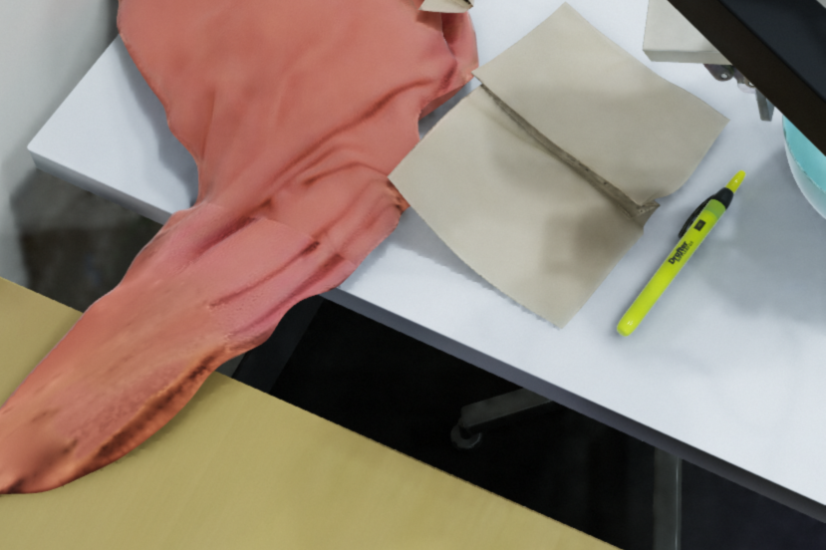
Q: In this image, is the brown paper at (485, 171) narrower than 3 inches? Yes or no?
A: No
